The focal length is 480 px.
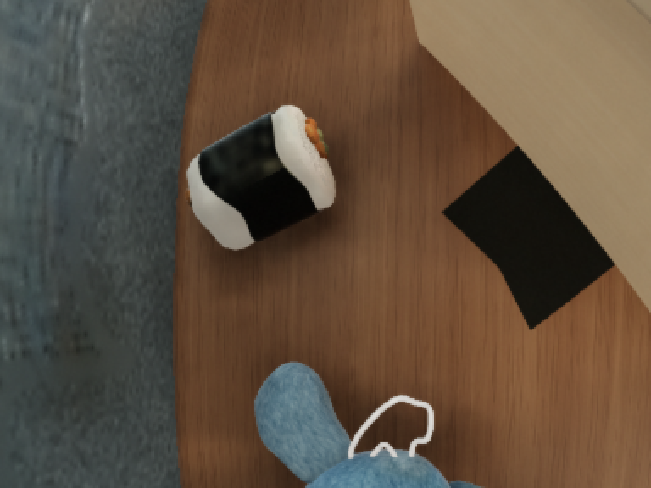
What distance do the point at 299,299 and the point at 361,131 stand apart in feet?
0.182

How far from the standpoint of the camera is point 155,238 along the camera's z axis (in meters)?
0.157

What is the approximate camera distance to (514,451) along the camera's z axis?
0.393ft

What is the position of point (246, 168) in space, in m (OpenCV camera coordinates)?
(-0.021, -0.020, 0.123)

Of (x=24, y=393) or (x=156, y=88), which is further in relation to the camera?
(x=156, y=88)

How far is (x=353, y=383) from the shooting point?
0.137 metres

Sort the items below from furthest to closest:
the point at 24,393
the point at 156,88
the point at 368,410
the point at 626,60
1. the point at 156,88
2. the point at 368,410
3. the point at 24,393
4. the point at 626,60

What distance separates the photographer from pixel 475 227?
132 mm

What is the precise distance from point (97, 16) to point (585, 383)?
179 mm

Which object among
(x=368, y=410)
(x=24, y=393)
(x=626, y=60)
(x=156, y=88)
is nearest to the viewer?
(x=626, y=60)

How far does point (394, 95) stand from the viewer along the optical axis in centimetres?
14.6

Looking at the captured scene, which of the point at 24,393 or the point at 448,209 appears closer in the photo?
the point at 24,393

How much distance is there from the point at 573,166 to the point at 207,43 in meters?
0.139

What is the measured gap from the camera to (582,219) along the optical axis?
12.0 cm

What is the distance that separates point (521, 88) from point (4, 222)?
0.125 metres

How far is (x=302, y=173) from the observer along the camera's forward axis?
12.2 cm

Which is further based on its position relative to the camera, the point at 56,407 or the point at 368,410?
the point at 368,410

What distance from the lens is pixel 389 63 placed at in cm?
14.8

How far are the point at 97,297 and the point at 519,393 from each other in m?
0.124

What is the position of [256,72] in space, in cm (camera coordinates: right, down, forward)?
(-2.5, -6.1, 16.2)

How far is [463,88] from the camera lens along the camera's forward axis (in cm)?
13.9

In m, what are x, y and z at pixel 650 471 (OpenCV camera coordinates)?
(0.094, 0.067, 0.106)
